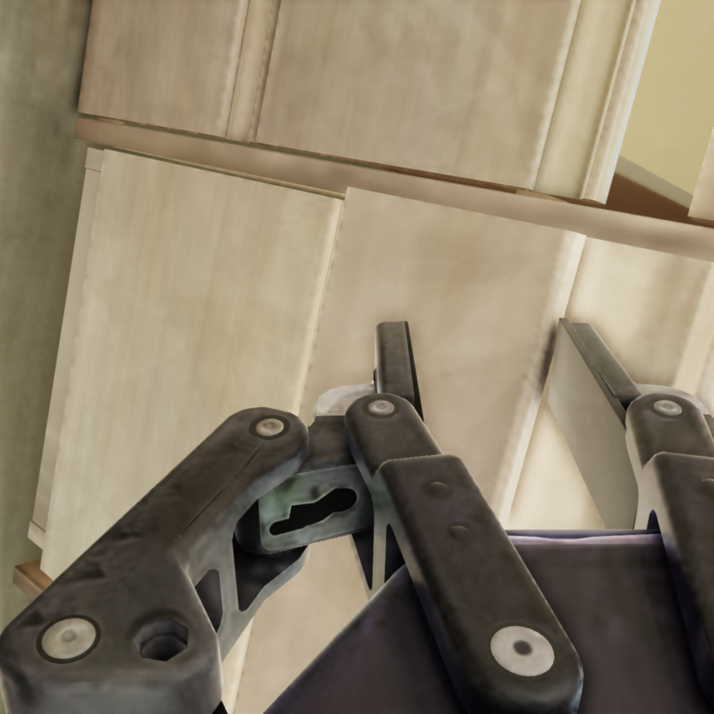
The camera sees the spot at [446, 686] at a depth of 7.9 centimeters.
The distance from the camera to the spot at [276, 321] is 52.4 centimeters.
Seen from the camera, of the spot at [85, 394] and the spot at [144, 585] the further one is the spot at [85, 394].
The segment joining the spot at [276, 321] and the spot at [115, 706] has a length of 45.3 centimeters.
